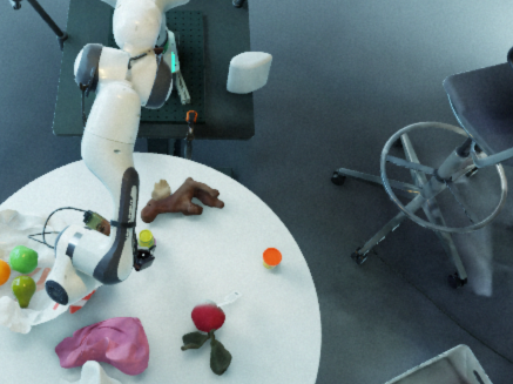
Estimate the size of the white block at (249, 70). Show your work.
True size ≈ 12.9 cm
Opposite edges: (246, 92), (252, 51)
Size in the image = √((252 - 246)² + (92 - 51)²) = 41 px
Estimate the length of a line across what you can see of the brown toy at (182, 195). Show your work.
True size ≈ 20.5 cm
Opposite edges: (146, 202), (218, 190)
Size in the image = √((218 - 146)² + (202 - 190)²) = 73 px
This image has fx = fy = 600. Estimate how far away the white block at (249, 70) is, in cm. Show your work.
Distance = focal length × true size / size in the image = 600 × 12.9 / 41 = 188.8 cm
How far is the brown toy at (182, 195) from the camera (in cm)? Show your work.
Distance = focal length × true size / size in the image = 600 × 20.5 / 73 = 168.5 cm
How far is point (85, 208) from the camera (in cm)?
171.3
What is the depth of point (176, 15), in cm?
196.9
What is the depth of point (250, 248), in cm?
167.0
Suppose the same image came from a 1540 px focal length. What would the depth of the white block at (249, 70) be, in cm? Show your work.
Distance = focal length × true size / size in the image = 1540 × 12.9 / 41 = 484.5 cm
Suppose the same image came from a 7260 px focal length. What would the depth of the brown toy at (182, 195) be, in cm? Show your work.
Distance = focal length × true size / size in the image = 7260 × 20.5 / 73 = 2038.8 cm
